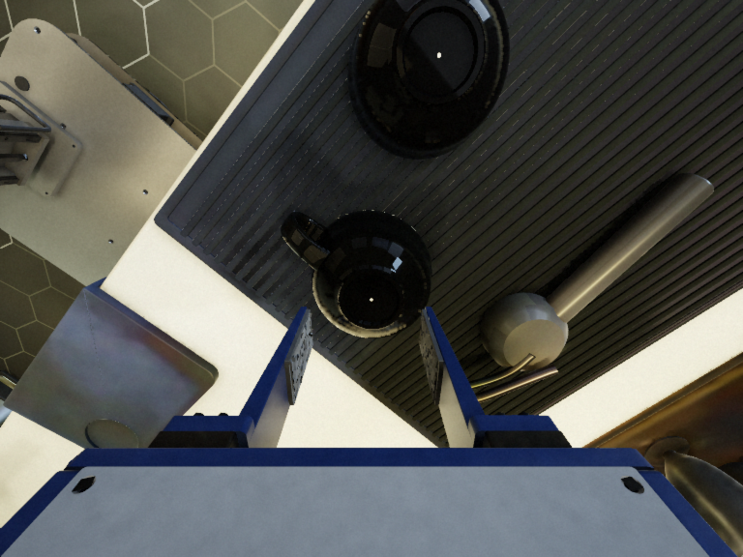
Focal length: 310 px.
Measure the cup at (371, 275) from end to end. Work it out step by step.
Physical size: about 10.0 cm
Edges: (341, 216), (400, 331)
Apparent size = sqrt((400 - 341)^2 + (331 - 216)^2) = 129 px
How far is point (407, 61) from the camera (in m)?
0.16
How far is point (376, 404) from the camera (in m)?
0.34
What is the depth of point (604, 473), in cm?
7.8
